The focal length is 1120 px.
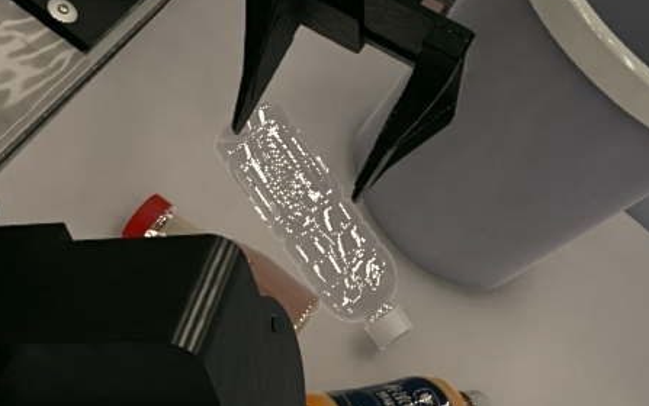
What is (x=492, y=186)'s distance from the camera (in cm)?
87.7

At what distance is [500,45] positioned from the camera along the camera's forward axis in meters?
0.829

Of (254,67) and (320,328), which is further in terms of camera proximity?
(320,328)

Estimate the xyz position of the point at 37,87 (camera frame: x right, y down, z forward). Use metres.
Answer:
(-0.210, -0.084, 0.818)

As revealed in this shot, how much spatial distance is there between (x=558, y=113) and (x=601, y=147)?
4.1 cm

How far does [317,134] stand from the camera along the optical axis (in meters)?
0.992

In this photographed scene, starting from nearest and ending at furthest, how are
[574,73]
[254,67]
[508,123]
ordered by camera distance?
[254,67], [574,73], [508,123]

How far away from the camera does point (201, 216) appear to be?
85.8cm

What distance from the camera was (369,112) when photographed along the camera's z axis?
3.458ft

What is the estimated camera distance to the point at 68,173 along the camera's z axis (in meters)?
0.808

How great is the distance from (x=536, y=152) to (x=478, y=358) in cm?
20.0

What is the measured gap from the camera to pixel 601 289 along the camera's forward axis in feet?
3.624

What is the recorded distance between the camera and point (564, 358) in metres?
1.010

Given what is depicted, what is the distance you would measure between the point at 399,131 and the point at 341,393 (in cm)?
24.0

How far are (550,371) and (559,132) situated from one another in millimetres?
262

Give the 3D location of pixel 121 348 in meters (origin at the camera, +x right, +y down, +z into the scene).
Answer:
(-0.044, 0.032, 0.247)

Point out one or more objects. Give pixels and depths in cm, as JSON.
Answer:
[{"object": "clear plastic bottle", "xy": [350, 264], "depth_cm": 83.3}]
